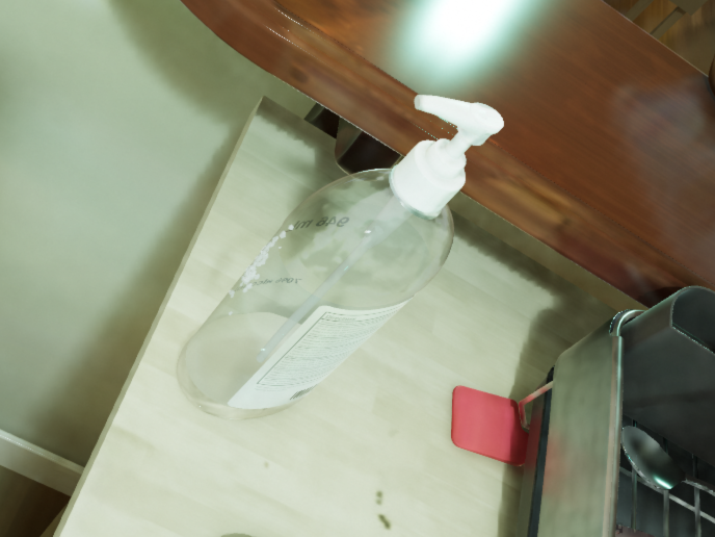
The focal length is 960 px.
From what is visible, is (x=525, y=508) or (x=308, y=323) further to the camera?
(x=525, y=508)

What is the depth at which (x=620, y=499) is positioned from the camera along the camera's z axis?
0.70 meters

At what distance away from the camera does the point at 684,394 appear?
0.66 m

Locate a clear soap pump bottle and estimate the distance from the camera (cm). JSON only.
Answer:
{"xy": [279, 360], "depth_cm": 53.4}

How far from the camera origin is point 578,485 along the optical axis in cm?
58.4

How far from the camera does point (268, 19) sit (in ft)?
1.92

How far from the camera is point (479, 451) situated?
68.6 centimetres

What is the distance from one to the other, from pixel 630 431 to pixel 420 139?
260mm

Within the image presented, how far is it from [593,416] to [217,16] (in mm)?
342

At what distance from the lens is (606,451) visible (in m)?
0.58

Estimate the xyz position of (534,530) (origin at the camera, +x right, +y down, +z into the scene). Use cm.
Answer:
(12.1, 17.9, 64.8)

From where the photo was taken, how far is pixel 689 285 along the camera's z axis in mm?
667

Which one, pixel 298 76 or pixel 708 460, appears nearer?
pixel 298 76

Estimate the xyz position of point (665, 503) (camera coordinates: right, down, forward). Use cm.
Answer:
(22.1, 16.8, 67.9)

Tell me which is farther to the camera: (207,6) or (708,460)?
(708,460)

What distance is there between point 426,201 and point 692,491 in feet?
1.39

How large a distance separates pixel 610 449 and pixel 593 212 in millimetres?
160

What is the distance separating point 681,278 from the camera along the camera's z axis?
664 millimetres

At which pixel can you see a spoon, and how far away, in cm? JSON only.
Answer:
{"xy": [651, 451], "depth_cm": 69.8}
